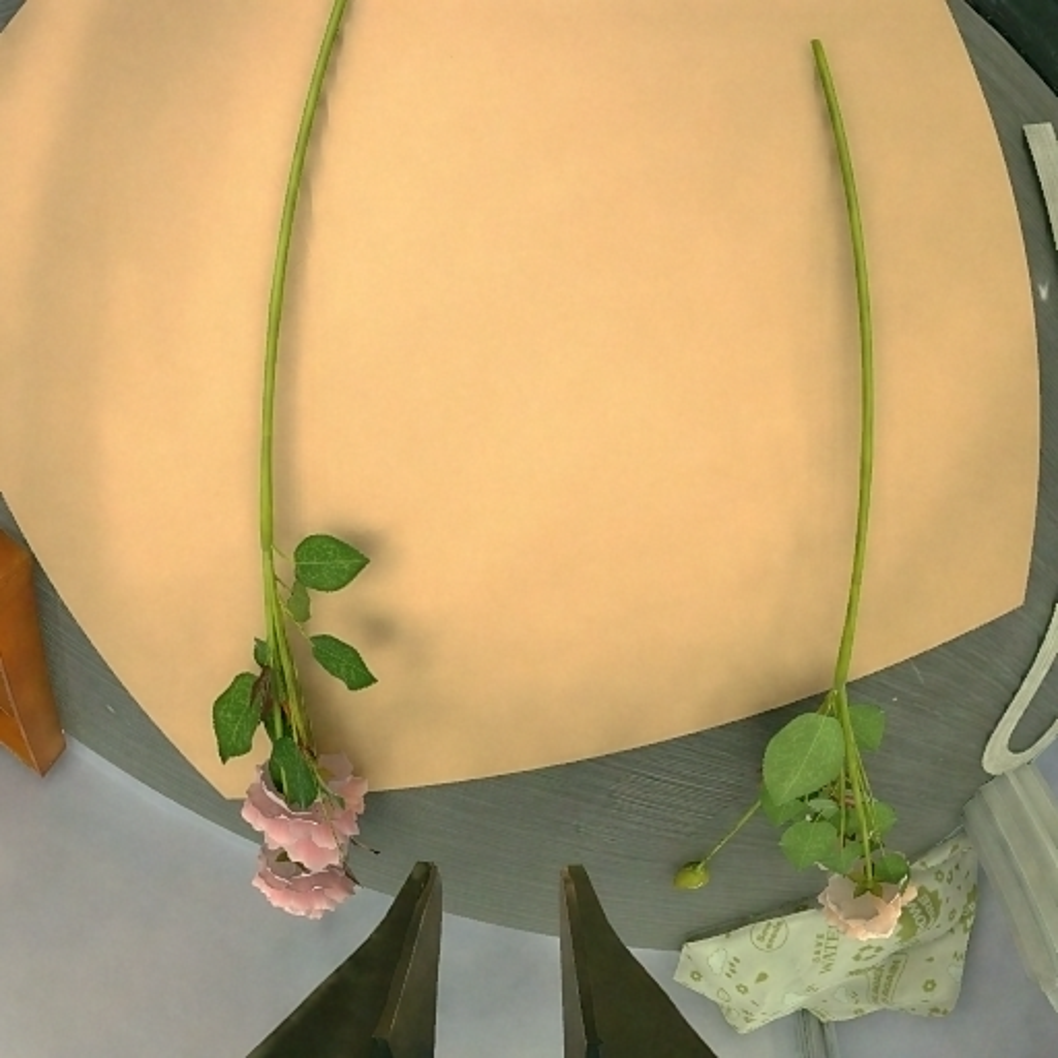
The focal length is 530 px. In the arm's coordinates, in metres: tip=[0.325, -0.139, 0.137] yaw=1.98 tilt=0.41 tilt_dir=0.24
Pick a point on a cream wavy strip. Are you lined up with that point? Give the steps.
Cream wavy strip: pixel (992, 759)
Where the gripper would land: (533, 628)
Offset right in the picture ≈ 0.348 m
Offset up in the picture ≈ -0.135 m
Picture right, in the arm's axes = (cos(yaw), sin(yaw)) = (cos(1.98), sin(1.98)) = (-0.398, 0.917)
Picture up, in the arm's axes = (-sin(yaw), cos(yaw)) = (-0.917, -0.398)
Move = offset right × picture right + offset up × picture up = 0.348 × (-0.398, 0.917) + (-0.135) × (-0.917, -0.398) = (-0.015, 0.373) m
New position = tip + move = (0.325, -0.139) + (-0.015, 0.373) = (0.310, 0.234) m
Distance to move = √((-0.015)² + 0.373²) = 0.373 m
Lined up (within 0.02 m)? 0.373 ≥ 0.02, so no
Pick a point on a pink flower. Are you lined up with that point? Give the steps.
Pink flower: pixel (296, 850)
Where the gripper would land: (533, 628)
Offset right in the picture ≈ -0.127 m
Offset up in the picture ≈ -0.122 m
Picture right, in the arm's axes = (cos(yaw), sin(yaw)) = (cos(1.98), sin(1.98)) = (-0.398, 0.917)
Picture up, in the arm's axes = (-sin(yaw), cos(yaw)) = (-0.917, -0.398)
Move = offset right × picture right + offset up × picture up = -0.127 × (-0.398, 0.917) + (-0.122) × (-0.917, -0.398) = (0.162, -0.068) m
New position = tip + move = (0.325, -0.139) + (0.162, -0.068) = (0.487, -0.207) m
Distance to move = √(0.162² + (-0.068)²) = 0.176 m
Lined up (within 0.02 m)? 0.176 ≥ 0.02, so no
